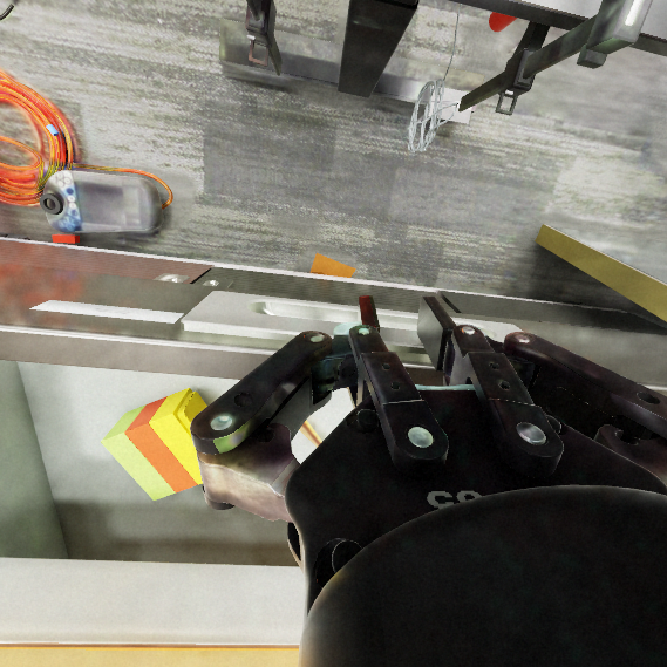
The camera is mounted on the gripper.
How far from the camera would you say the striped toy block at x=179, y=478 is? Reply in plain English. Measured from the camera, the striped toy block at x=179, y=478 is 255 millimeters away.
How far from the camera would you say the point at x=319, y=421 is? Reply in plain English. Measured from the camera, the point at x=319, y=421 is 277 millimeters away.
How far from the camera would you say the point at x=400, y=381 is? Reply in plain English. Measured from the camera, the point at x=400, y=381 is 91 millimeters away.
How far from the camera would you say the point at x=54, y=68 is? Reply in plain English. Measured from the camera, the point at x=54, y=68 is 794 millimeters away.
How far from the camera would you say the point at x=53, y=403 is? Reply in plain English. Measured from the camera, the point at x=53, y=403 is 263 millimeters away.
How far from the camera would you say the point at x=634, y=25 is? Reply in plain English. Measured from the camera, the point at x=634, y=25 is 175 millimeters away.
